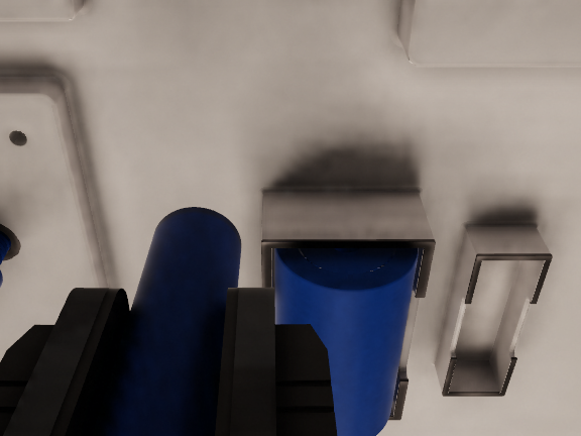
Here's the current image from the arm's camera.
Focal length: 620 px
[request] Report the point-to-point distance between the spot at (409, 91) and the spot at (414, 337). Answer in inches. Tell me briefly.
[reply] roughly 3.2 inches
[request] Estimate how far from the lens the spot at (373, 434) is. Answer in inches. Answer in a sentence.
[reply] The camera is 6.5 inches from the spot at (373, 434).
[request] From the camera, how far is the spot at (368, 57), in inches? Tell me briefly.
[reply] Depth: 5.3 inches.
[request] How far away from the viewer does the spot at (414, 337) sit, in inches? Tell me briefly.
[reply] Maybe 7.4 inches.
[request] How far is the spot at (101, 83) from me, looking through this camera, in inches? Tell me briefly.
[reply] Somewhere near 5.4 inches.
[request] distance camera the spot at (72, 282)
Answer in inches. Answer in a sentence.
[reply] The depth is 6.3 inches.
